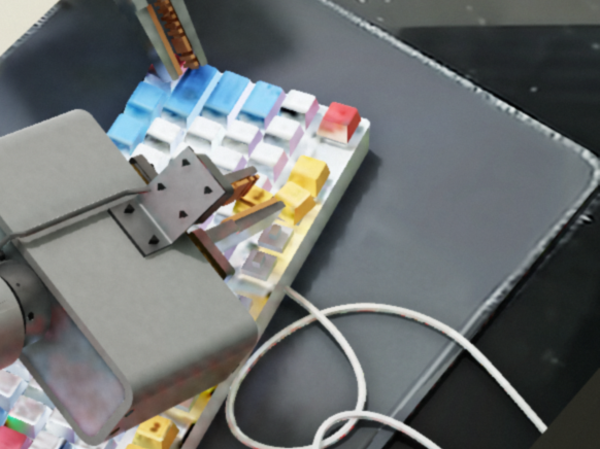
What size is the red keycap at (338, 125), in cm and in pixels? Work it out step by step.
True span: about 1.8 cm
Edge pixels: (333, 139), (347, 106)
Span in pixels = sqrt((347 - 333)^2 + (139 - 106)^2) = 36 px
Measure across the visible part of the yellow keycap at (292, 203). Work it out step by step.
True span: about 1.8 cm
Edge pixels: (279, 190), (305, 215)
Span in pixels = sqrt((305 - 279)^2 + (215 - 190)^2) = 36 px
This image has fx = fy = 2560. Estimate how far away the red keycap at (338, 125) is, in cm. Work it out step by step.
Depth = focal length * true span / span in pixels = 2560 * 1.8 / 36 = 128.0 cm
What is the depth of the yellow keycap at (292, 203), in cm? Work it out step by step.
Depth = focal length * true span / span in pixels = 2560 * 1.8 / 36 = 128.0 cm
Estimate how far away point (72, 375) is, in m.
1.087
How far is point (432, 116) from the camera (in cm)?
130.0
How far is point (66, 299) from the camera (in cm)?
107.6
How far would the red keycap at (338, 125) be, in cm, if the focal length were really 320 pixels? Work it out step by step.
Depth = focal length * true span / span in pixels = 320 * 1.8 / 36 = 16.0 cm
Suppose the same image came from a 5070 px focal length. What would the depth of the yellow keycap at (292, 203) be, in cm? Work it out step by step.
Depth = focal length * true span / span in pixels = 5070 * 1.8 / 36 = 253.5 cm
